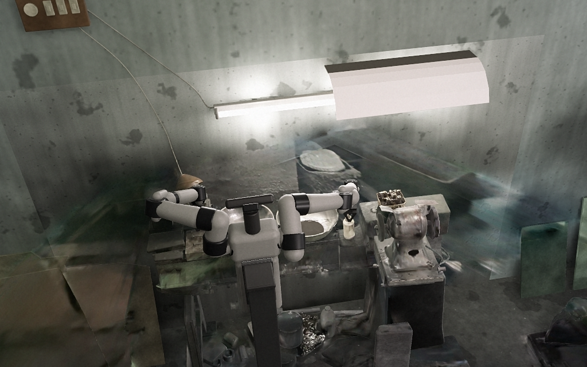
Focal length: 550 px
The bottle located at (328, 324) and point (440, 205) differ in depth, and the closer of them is point (440, 205).
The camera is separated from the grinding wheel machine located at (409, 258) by 2.49 meters.
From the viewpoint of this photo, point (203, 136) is 2.73 meters away.
